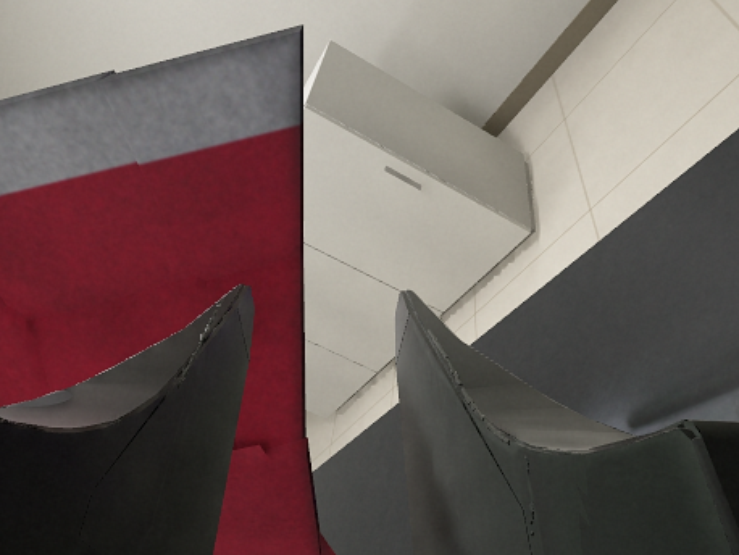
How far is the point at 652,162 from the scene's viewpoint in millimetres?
1808

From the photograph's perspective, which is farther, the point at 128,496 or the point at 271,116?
the point at 271,116

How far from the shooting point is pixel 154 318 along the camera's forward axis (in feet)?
0.71

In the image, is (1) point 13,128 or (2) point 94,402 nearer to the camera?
(2) point 94,402

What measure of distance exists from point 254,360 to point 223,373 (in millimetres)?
106

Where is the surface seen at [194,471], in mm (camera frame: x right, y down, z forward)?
(-29, 33, 100)

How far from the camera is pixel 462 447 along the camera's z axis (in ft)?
0.28

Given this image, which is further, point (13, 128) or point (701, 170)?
point (701, 170)

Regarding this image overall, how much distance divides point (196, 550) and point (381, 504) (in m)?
0.67

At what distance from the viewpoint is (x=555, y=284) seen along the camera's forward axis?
0.62 metres

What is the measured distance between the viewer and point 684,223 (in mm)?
497

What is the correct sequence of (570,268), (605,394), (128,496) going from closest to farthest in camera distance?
(128,496) < (605,394) < (570,268)

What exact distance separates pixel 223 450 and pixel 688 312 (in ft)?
1.39

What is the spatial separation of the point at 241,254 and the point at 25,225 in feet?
0.24

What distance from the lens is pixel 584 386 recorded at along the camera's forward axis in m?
0.52

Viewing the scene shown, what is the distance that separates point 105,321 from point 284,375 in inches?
2.71

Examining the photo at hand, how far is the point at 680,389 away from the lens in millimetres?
430

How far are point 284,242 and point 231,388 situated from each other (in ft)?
0.29

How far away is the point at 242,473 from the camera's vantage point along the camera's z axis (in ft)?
0.76

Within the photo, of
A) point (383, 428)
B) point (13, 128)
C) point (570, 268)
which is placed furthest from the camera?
point (383, 428)

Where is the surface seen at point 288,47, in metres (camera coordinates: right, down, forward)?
(-0.024, -0.066, 0.171)

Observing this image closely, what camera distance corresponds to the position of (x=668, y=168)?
1731mm

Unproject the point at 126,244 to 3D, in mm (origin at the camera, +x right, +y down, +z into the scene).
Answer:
(-83, -11, 202)
